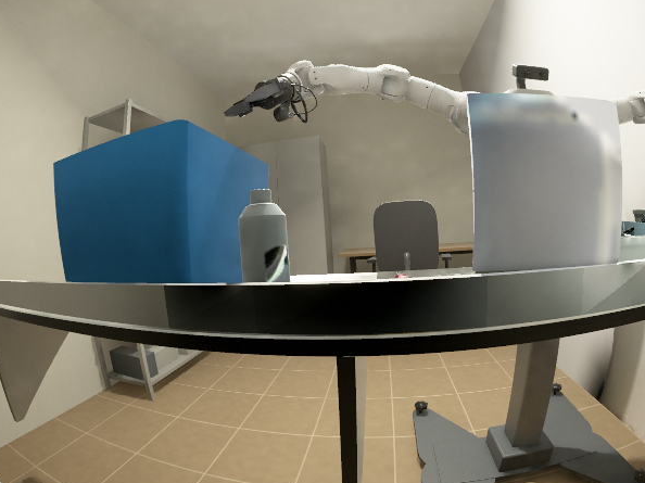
What's the spatial distance between the gray container at (261,224) and pixel (500,354) in centimetres? Roughly is fine. Answer: 222 cm.
Which has more distance from the camera: pixel (65,248) or the rectangular box at (531,214)? Answer: Pixel (65,248).
i need the depth for the gray container at (261,224)
[centimetres] Roughly is fine. Answer: 38 cm.
